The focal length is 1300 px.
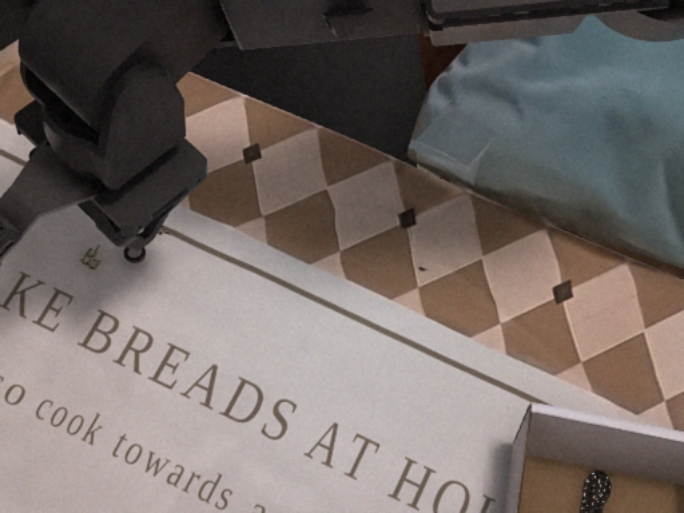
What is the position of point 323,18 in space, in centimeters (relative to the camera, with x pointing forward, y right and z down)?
(67.6, -0.9, -12.4)

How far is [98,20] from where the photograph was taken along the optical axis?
658mm

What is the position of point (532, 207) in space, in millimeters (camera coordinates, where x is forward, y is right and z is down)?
(926, 135, -35)

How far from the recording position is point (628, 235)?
2.947ft

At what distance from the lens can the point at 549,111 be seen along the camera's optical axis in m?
0.862

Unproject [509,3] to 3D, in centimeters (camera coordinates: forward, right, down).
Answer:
(61.5, 7.9, -12.0)

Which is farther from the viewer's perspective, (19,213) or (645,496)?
(645,496)

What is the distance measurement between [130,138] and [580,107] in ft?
1.036

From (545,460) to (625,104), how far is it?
0.235 m

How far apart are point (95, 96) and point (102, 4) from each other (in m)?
0.048

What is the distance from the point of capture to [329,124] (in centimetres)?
121.1

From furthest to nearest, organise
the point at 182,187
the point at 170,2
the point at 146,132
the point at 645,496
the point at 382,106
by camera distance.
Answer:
the point at 382,106 → the point at 645,496 → the point at 182,187 → the point at 146,132 → the point at 170,2

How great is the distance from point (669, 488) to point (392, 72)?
0.540 m

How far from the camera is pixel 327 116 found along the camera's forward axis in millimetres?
1215

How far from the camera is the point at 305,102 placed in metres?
1.221

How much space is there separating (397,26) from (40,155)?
0.716 feet

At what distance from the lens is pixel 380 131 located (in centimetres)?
121.0

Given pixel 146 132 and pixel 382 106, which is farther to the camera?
pixel 382 106

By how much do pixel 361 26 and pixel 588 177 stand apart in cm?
25.5

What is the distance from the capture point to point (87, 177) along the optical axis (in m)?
0.742

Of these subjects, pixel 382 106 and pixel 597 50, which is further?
pixel 382 106

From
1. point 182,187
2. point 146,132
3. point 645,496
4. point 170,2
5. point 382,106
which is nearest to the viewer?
point 170,2

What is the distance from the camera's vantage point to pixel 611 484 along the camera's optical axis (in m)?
0.835
